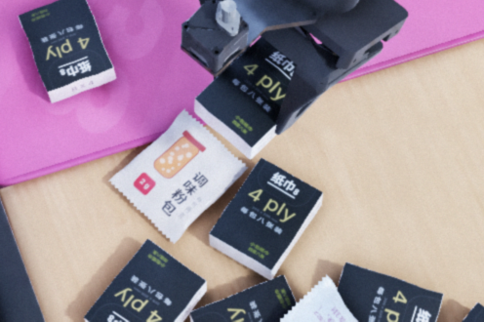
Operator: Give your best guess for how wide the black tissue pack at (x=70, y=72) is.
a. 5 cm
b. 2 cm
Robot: a
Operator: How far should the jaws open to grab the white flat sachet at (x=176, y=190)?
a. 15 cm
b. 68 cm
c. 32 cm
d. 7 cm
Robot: d
